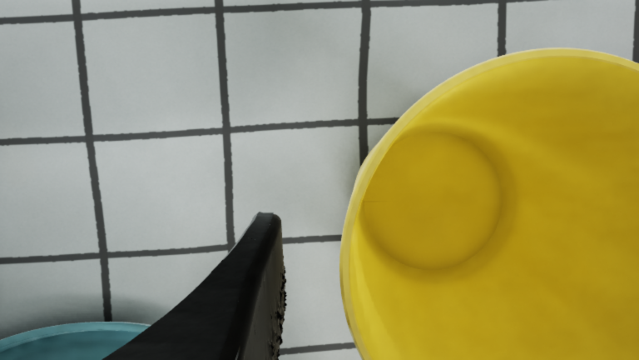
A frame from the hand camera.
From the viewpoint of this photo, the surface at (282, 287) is 0.104 m away.
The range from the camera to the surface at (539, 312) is 0.131 m.
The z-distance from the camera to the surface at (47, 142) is 0.161 m.
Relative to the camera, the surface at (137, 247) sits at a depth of 0.166 m.
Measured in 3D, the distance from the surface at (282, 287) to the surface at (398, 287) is 0.057 m.
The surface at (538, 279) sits 0.140 m from the camera.
